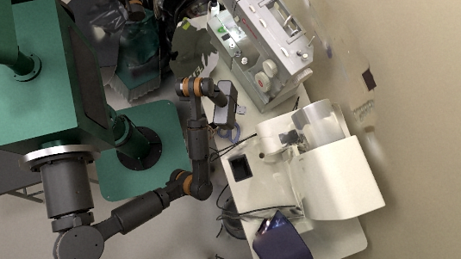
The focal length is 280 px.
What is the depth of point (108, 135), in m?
0.769
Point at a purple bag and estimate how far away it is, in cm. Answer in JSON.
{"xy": [282, 234], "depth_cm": 96.2}
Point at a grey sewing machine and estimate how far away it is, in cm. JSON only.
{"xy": [255, 23], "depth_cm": 85.0}
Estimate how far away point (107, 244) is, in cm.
167.8
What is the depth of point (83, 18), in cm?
134.9
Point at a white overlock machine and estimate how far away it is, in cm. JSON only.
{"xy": [312, 147], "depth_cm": 83.3}
